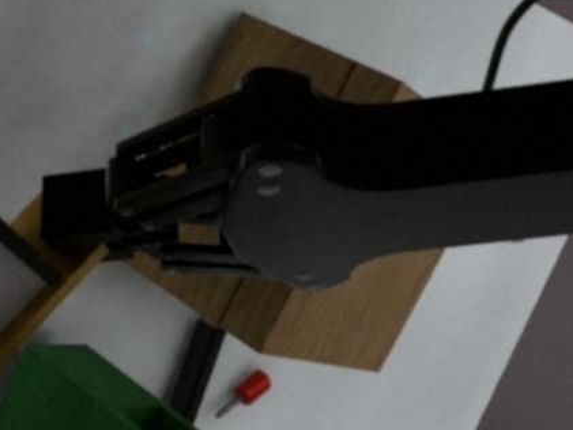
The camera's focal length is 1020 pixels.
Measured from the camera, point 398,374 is 64 cm away.
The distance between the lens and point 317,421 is 58 cm.
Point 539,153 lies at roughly 24 cm from the camera.
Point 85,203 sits 26 cm from the camera.
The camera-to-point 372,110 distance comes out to 25 cm.
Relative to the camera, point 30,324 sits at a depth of 26 cm.
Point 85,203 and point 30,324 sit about 3 cm from each other.
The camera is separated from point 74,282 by 27 cm.
